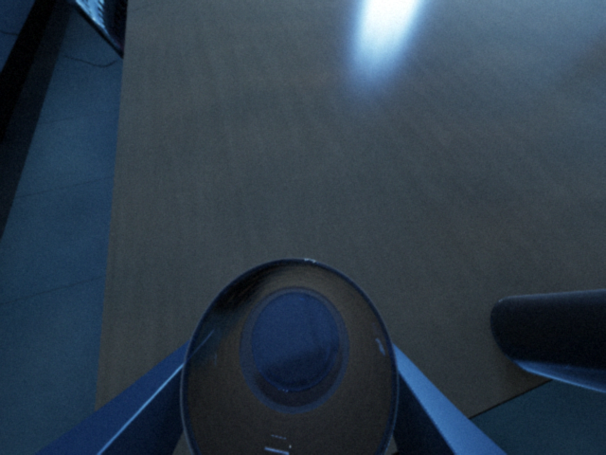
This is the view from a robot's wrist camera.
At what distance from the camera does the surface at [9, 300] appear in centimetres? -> 88.5
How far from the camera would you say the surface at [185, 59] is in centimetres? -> 35.6
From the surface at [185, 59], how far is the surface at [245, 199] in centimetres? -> 32.6
